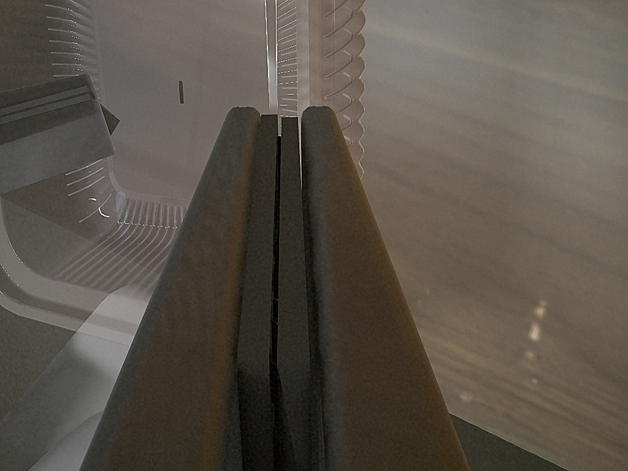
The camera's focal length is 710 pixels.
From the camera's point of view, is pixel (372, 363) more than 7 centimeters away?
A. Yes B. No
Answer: B.
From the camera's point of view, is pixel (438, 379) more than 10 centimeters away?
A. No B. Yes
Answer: B.
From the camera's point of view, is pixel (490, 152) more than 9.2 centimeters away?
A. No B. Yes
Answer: B.
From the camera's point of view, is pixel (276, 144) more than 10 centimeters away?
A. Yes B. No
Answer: B.
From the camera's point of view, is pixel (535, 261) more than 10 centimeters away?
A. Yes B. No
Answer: A.
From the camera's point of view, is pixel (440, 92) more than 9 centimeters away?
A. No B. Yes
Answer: B.
